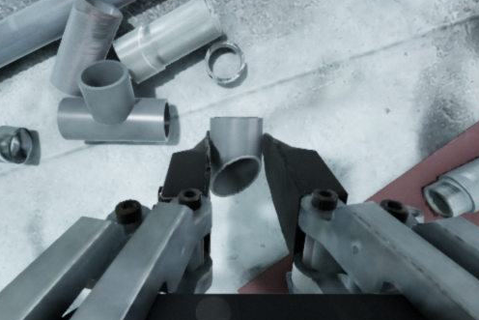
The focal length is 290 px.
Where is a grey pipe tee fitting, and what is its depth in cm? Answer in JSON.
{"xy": [102, 94], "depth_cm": 15.2}
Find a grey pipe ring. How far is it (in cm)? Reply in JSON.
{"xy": [20, 145], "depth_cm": 19.9}
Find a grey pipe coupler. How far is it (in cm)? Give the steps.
Pixel: (177, 25)
Edge pixels: (122, 63), (216, 12)
Span in pixels = sqrt((216 - 122)^2 + (63 - 12)^2) = 107 px
True span: about 6.0 cm
Distance from the camera = focal length * true span / span in pixels = 290 * 6.0 / 107 = 16.3 cm
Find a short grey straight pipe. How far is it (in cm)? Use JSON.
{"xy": [96, 27], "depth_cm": 15.5}
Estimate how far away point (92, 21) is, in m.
0.153
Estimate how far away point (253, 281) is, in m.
0.212
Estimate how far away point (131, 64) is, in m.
0.167
